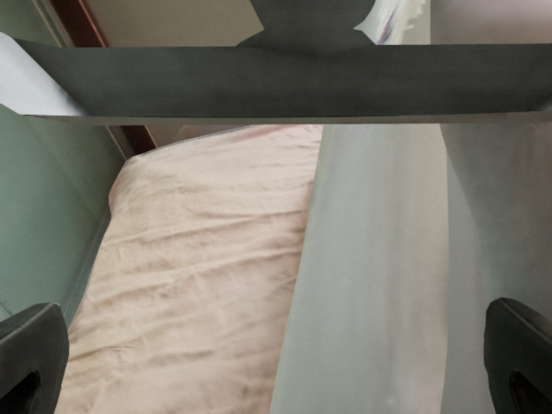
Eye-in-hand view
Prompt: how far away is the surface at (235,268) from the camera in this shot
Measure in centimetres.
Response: Depth: 55.2 centimetres.

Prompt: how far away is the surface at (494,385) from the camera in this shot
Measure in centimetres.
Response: Depth: 10.6 centimetres.

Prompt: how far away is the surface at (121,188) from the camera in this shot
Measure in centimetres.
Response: Depth: 76.9 centimetres.

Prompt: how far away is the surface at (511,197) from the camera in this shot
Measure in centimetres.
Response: Depth: 10.2 centimetres.

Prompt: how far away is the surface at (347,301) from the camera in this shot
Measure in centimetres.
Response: Depth: 18.9 centimetres.

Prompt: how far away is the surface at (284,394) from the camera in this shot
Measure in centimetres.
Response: Depth: 23.8 centimetres.

